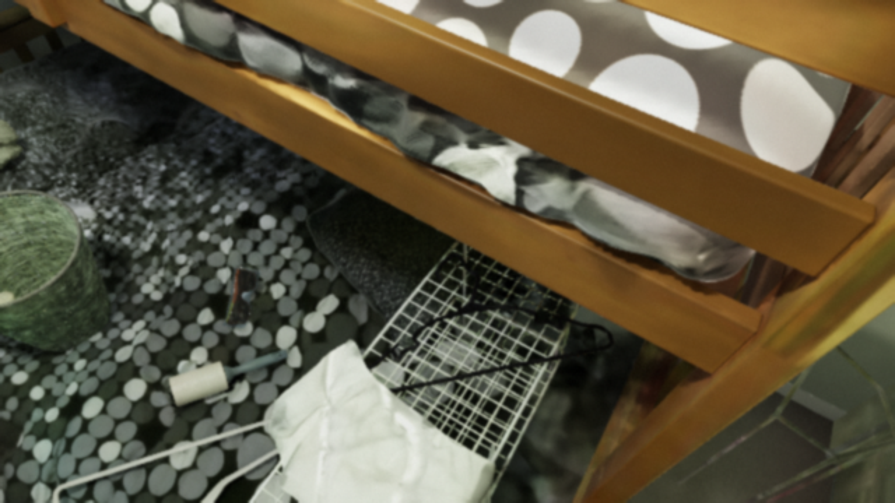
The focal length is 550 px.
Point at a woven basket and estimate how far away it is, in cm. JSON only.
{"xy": [70, 295], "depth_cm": 105.6}
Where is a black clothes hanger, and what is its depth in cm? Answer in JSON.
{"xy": [466, 310], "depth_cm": 90.2}
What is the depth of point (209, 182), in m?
1.510
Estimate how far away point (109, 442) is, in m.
1.067
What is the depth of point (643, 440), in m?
0.709
